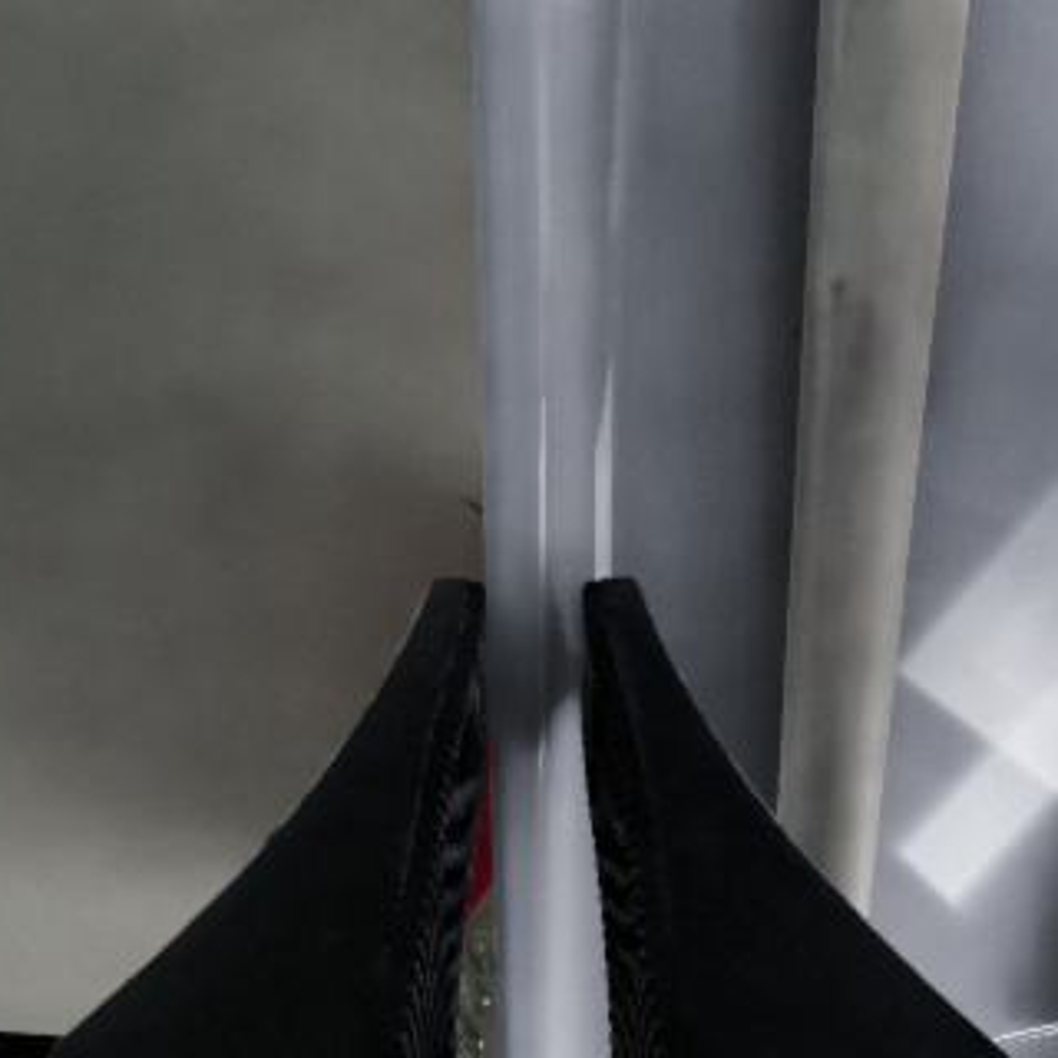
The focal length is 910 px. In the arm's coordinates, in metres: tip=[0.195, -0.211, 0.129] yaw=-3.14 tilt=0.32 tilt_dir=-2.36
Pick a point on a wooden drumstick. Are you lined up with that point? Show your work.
Wooden drumstick: at (907, 150)
Where the gripper would land: (419, 379)
Gap right in the picture ≈ 0.038 m
Gap up in the picture ≈ 0.060 m
Picture right, in the arm's axes = (cos(yaw), sin(yaw)) = (cos(-3.14), sin(-3.14)) = (-1.000, -0.002)
Picture up, in the arm's axes = (-sin(yaw), cos(yaw)) = (0.002, -1.000)
Move = gap right · picture right + gap up · picture up = 0.038 · (-1.000, -0.002) + 0.060 · (0.002, -1.000) = (-0.038, -0.060) m
Target = tip + move = (0.195, -0.211) + (-0.038, -0.060) = (0.157, -0.271) m
Distance to move = √((-0.038)² + (-0.060)²) = 0.071 m
Lined up (within 0.02 m)? 0.071 ≥ 0.02, so no
